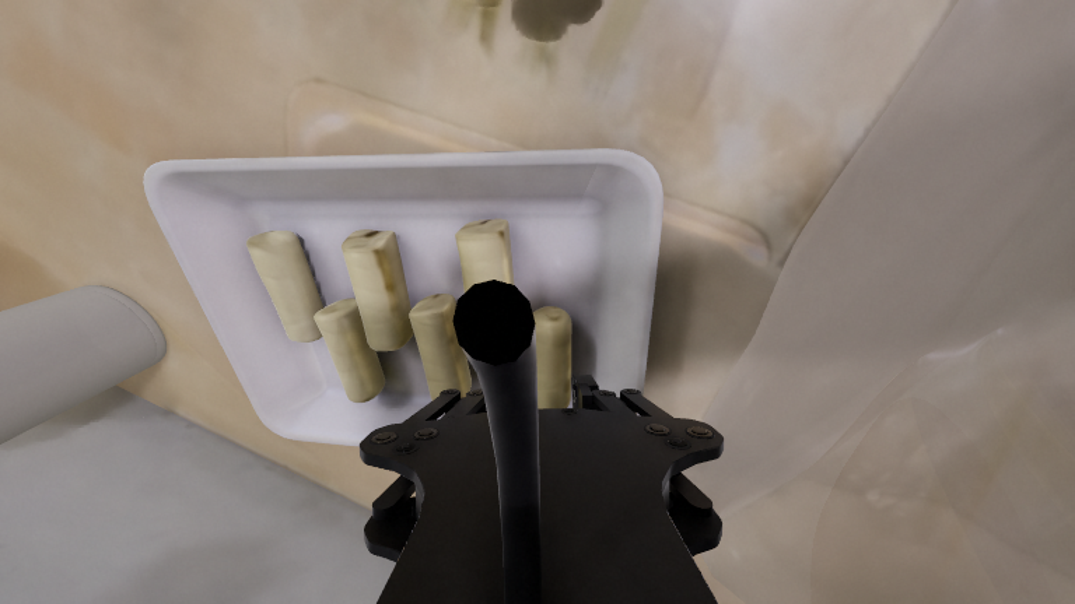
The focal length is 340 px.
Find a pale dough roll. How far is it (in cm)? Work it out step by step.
Location: (294, 304)
Edges: (268, 232), (313, 341)
Size in the image = sqrt((313 - 268)^2 + (341 - 232)^2) = 118 px
Actual size: about 6.5 cm
Distance = focal length * actual size / size in the image = 340 * 6.5 / 118 = 18.7 cm
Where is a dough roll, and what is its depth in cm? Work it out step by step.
Location: (367, 375)
Edges: (332, 303), (372, 398)
Size in the image = sqrt((372 - 332)^2 + (398 - 303)^2) = 103 px
Actual size: about 6.4 cm
Distance = focal length * actual size / size in the image = 340 * 6.4 / 103 = 21.1 cm
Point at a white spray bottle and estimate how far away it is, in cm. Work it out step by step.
Location: (90, 343)
Edges: (36, 300), (87, 399)
Size in the image = sqrt((87 - 36)^2 + (399 - 300)^2) = 111 px
Actual size: about 6.7 cm
Distance = focal length * actual size / size in the image = 340 * 6.7 / 111 = 20.5 cm
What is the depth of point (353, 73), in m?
0.157
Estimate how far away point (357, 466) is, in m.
0.289
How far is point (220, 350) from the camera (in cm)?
25.1
